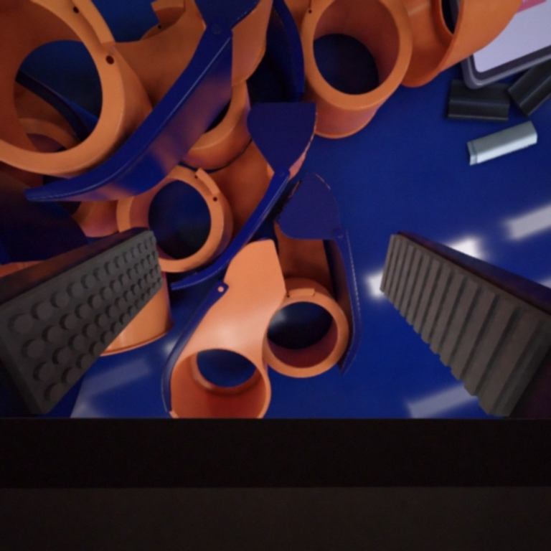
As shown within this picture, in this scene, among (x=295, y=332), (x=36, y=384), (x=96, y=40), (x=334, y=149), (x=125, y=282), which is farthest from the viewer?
(x=295, y=332)

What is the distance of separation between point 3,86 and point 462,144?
0.326m

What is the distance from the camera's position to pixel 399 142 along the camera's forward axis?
21.6 cm

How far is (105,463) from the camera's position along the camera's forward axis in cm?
1.8

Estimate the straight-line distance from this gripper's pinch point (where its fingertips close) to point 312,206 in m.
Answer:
0.075

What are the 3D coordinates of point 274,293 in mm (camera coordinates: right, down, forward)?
(-1, 12, 172)

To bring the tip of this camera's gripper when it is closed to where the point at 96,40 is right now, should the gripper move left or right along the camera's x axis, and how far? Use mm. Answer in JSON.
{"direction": "left", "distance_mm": 75}

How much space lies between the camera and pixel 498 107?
212 mm

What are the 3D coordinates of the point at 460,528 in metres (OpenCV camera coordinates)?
(0.011, 0.016, 0.015)

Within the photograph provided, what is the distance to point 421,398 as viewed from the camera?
270 millimetres

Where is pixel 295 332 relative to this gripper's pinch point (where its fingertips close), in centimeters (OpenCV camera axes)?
(2.1, 6.8, 14.5)

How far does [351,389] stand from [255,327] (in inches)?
6.06

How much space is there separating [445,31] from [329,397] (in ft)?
1.110

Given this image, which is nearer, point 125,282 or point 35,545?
point 35,545

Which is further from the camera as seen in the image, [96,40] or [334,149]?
[334,149]

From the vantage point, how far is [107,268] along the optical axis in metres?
0.060

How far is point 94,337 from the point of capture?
0.058 m

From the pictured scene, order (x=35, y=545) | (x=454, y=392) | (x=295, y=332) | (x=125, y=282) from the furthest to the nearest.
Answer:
(x=454, y=392)
(x=295, y=332)
(x=125, y=282)
(x=35, y=545)

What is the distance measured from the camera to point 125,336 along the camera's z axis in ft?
0.541

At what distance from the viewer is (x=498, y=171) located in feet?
0.741

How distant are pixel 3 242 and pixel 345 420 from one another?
160mm

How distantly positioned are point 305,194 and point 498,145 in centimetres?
19.3

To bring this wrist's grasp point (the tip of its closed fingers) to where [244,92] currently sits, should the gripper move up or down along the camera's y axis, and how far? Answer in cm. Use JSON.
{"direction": "up", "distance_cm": 10.8}

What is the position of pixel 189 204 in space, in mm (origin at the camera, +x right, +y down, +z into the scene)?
(-77, -63, 217)

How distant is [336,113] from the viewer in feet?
0.569

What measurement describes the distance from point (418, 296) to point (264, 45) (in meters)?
0.177

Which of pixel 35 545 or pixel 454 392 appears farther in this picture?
pixel 454 392
